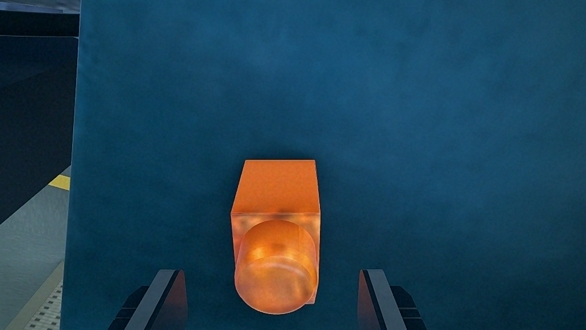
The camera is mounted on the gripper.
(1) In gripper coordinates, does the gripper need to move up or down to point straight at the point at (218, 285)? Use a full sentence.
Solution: To aim directly at the point at (218, 285), the end effector must shift, in its own frame, down.
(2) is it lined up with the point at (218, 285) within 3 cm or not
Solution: nope
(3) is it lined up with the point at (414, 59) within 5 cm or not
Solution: nope
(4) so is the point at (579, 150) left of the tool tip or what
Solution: nope
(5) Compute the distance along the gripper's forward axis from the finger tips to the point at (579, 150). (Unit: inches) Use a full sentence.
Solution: To be level with the point at (579, 150), the gripper must still advance 1.8 in.
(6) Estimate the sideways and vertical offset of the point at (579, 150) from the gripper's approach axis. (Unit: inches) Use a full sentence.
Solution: The in-plane displacement from the gripper axis to the point at (579, 150) amounts to 4.9 in to the right and 1.4 in up.
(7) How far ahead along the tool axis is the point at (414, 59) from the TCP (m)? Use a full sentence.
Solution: Projected onto the approach axis, the distance from the fingertips to the point at (414, 59) comes to 0.043 m.
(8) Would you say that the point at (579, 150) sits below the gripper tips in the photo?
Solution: Nope.
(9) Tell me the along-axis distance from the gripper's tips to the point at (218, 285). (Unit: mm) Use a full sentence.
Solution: Only counting the approach direction, the point at (218, 285) is forward of the fingertip plane by 58 mm.
